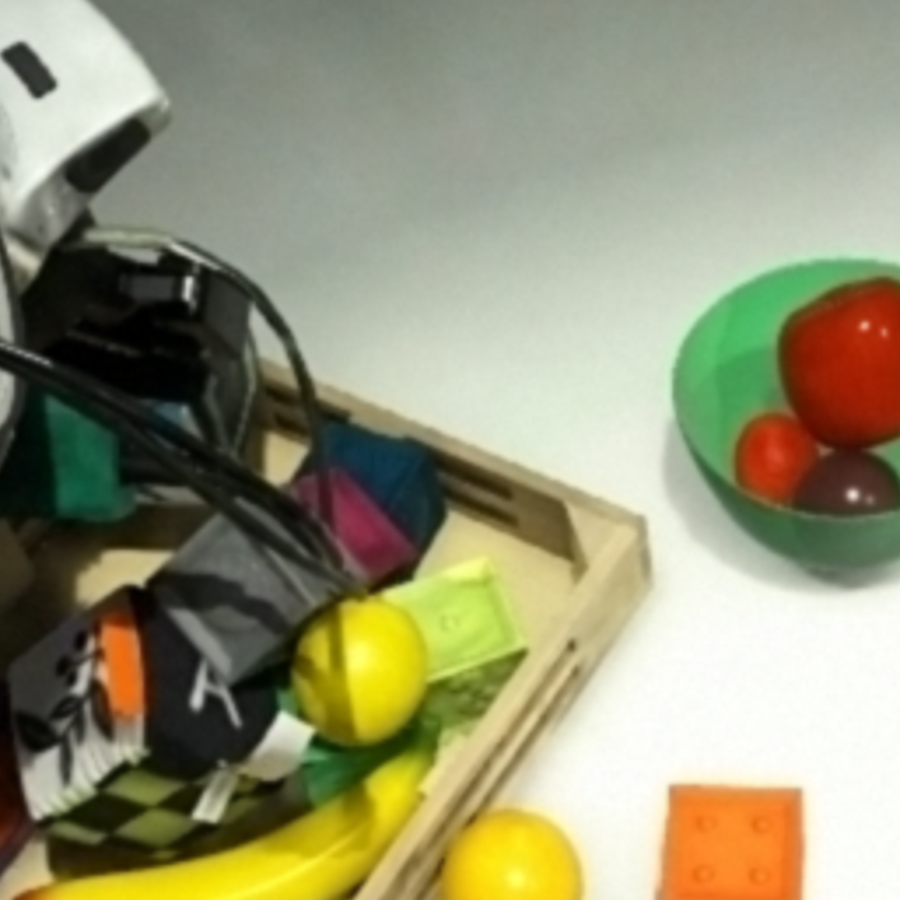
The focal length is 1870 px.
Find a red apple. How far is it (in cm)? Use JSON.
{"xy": [835, 351], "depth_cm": 82.5}
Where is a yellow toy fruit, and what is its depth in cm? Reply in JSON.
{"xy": [527, 887], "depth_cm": 73.1}
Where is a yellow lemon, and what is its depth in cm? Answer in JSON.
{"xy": [383, 663], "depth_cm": 73.7}
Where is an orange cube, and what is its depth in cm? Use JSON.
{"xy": [751, 838], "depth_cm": 73.8}
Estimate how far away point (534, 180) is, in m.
1.043
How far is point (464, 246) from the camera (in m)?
1.017
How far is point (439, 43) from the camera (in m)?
1.119
